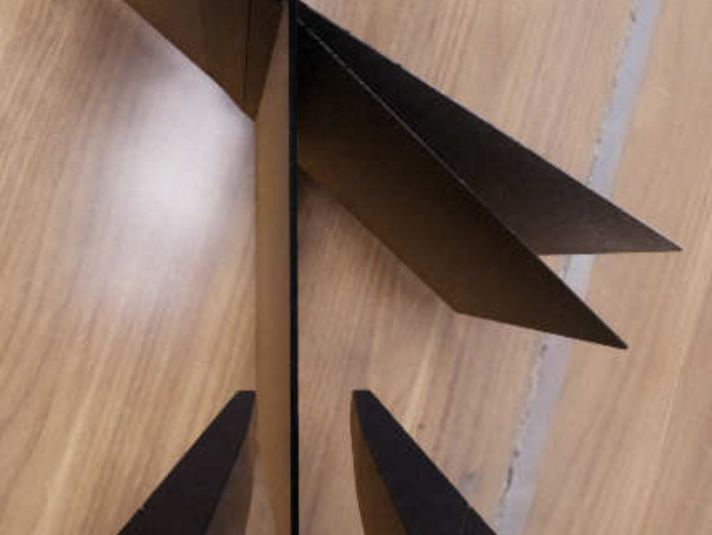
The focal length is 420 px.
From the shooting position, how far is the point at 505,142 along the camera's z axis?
139mm

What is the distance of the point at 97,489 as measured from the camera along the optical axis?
0.675 ft

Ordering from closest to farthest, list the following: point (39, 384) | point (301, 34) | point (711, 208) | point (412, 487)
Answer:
1. point (412, 487)
2. point (301, 34)
3. point (39, 384)
4. point (711, 208)

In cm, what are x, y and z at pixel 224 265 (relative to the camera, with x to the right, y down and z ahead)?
(-7.4, -0.2, 22.3)

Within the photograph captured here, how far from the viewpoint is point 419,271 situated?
0.773ft

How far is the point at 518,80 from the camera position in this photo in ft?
0.900

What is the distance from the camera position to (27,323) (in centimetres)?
19.4

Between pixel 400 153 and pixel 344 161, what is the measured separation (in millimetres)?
44

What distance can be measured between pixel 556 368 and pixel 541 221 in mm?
139

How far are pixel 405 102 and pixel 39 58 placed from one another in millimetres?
197

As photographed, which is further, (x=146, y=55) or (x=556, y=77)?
(x=556, y=77)

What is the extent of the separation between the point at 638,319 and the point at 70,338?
34.5 cm

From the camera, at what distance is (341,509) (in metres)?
0.245

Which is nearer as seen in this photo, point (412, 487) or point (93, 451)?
point (412, 487)

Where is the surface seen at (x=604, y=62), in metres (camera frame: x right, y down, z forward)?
(0.158, -0.135, 0.292)

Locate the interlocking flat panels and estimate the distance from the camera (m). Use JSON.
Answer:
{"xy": [339, 128], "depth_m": 0.156}

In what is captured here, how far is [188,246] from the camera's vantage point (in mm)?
217

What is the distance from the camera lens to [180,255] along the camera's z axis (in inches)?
8.51
